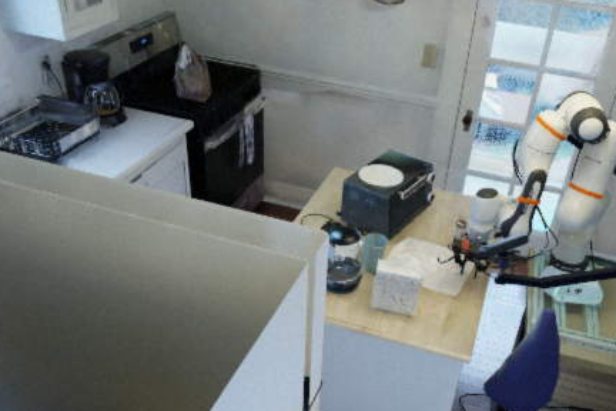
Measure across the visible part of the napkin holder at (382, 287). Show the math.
True size ≈ 15.6 cm
Opposite edges: (372, 292), (419, 301)
Size in pixels = √((419 - 372)² + (301 - 292)²) = 48 px
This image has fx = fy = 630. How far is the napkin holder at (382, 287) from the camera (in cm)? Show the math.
Distance from the camera = focal length × true size / size in pixels = 630 × 15.6 / 48 = 204.8 cm
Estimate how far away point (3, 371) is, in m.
1.30
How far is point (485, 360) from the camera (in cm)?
321.7
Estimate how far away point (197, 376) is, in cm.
109.1
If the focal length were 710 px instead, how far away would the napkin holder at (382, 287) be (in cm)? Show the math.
Distance from the camera = focal length × true size / size in pixels = 710 × 15.6 / 48 = 230.8 cm
